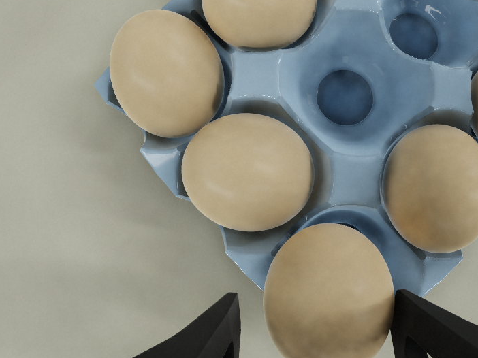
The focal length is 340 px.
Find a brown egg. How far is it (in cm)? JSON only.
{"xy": [306, 280], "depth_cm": 8.6}
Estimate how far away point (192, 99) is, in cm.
10.5
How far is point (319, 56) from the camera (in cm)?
12.9
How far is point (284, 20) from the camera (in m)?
0.100
